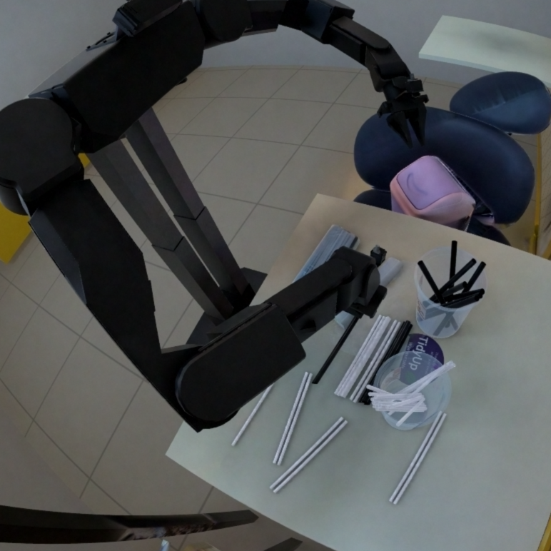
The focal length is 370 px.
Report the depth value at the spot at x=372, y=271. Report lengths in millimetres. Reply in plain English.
Approximately 569 mm.
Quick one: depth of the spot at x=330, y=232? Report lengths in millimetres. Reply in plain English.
Somewhere near 898 mm.
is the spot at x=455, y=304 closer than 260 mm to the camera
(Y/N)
N
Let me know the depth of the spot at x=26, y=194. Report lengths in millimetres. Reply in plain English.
Close to 327 mm.
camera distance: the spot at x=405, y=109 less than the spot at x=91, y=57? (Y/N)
N
